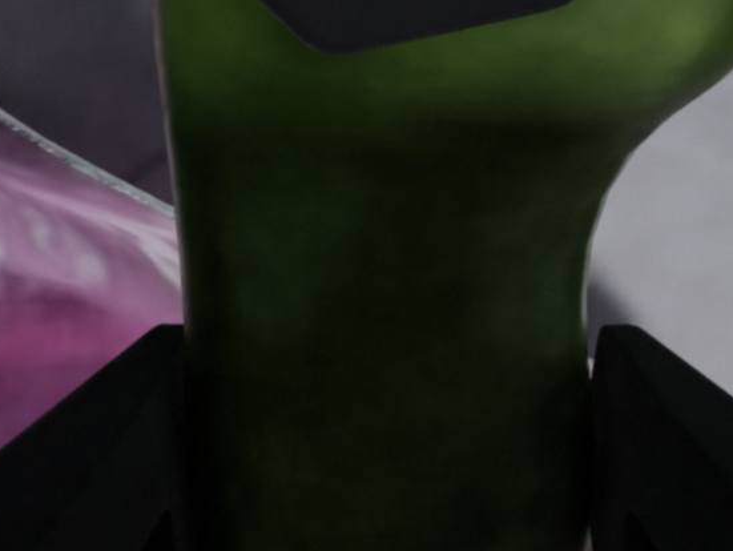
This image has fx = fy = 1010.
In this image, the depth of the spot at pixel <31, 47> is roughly 0.31 meters.
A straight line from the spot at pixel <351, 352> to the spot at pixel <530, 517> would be 0.02 meters long.
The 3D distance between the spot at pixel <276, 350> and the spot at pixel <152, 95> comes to 0.26 meters.
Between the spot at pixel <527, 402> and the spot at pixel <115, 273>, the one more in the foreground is the spot at pixel <527, 402>.
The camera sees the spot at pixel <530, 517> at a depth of 0.08 meters.
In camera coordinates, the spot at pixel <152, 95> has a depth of 0.31 meters.
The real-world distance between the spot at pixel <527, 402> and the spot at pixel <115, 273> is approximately 0.18 meters.
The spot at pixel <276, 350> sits 0.07 meters from the camera.
